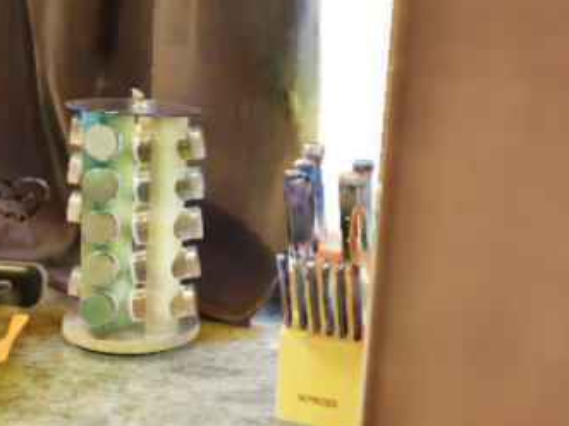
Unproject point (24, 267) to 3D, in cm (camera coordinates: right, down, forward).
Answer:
(-17.2, 3.6, 53.8)

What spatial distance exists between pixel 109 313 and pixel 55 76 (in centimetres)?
45.5

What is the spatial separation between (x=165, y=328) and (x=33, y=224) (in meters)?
0.442

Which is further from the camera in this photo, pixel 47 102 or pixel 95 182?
pixel 47 102

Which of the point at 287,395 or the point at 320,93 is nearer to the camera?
the point at 287,395

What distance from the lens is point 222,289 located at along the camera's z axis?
50.95 inches

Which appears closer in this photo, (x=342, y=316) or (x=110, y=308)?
(x=342, y=316)

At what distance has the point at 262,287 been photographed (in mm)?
1282

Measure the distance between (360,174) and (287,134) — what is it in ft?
1.441

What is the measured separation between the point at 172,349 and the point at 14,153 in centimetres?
51.8

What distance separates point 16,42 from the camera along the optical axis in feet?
4.618

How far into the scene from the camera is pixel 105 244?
3.553ft

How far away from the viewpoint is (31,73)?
142.0 cm

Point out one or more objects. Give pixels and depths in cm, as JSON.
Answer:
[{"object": "spice jar", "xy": [93, 188], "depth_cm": 104.0}]

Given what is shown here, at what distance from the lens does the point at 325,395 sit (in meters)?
0.903

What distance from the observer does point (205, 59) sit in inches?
51.10

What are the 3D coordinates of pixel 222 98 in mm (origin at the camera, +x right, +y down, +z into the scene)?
(-101, -187, 1307)

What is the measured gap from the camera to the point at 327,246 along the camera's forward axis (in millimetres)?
937
